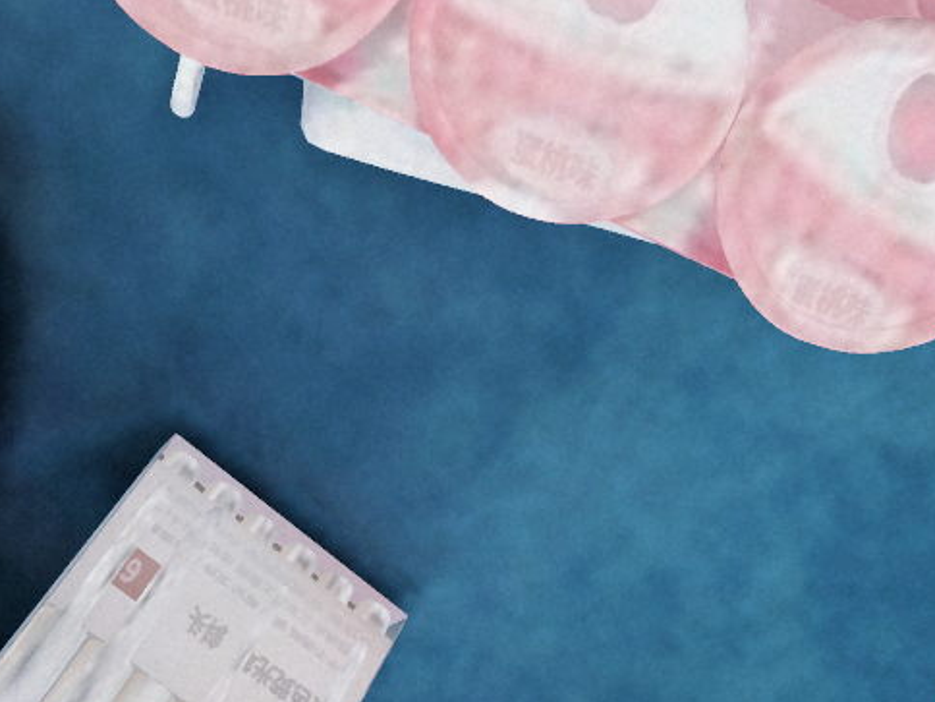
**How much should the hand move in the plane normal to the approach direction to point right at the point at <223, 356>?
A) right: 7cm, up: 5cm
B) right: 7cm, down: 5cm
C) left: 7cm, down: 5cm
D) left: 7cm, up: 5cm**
C

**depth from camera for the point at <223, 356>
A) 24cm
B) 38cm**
B

